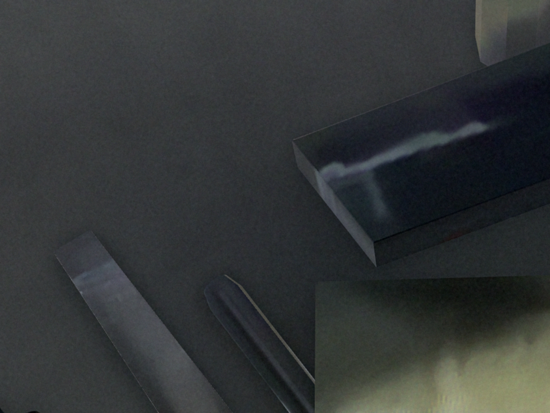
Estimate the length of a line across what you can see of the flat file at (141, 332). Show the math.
Physical size ≈ 1.5 cm
Opposite edges: (118, 351), (159, 319)
Apparent size = sqrt((159 - 118)^2 + (351 - 319)^2) = 52 px
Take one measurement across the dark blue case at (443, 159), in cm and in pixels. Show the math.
Physical size ≈ 4.2 cm
Opposite edges: (418, 92), (471, 232)
Apparent size = sqrt((471 - 418)^2 + (232 - 92)^2) = 150 px
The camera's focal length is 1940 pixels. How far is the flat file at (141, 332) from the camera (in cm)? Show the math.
Depth = focal length * physical size / apparent size = 1940 * 1.5 / 52 = 56.0 cm
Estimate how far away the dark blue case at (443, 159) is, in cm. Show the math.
Depth = focal length * physical size / apparent size = 1940 * 4.2 / 150 = 54.3 cm
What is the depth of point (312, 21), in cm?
57.8
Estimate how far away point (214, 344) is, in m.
0.547
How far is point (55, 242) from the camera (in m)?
0.562
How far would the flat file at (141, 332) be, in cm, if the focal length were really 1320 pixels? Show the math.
Depth = focal length * physical size / apparent size = 1320 * 1.5 / 52 = 38.1 cm
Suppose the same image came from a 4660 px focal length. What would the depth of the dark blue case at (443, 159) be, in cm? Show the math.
Depth = focal length * physical size / apparent size = 4660 * 4.2 / 150 = 130.5 cm
